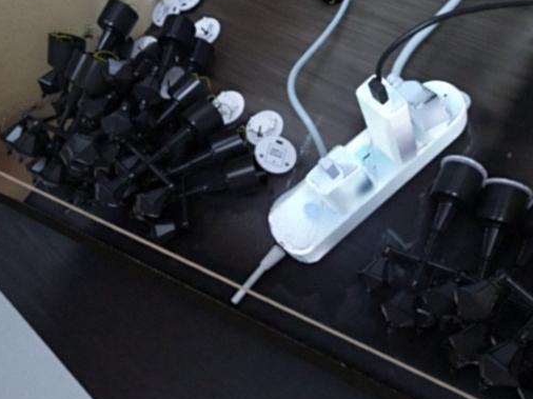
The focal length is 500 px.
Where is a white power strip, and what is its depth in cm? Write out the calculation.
Location: (316, 224)
Edges: (349, 142), (393, 192)
Apparent size = sqrt((393 - 349)^2 + (192 - 142)^2) = 67 px
Actual size: about 5.7 cm
Distance from the camera = focal length * actual size / apparent size = 500 * 5.7 / 67 = 42.5 cm
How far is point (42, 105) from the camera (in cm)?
52.4
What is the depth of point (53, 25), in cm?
49.5
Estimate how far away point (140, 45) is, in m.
0.567
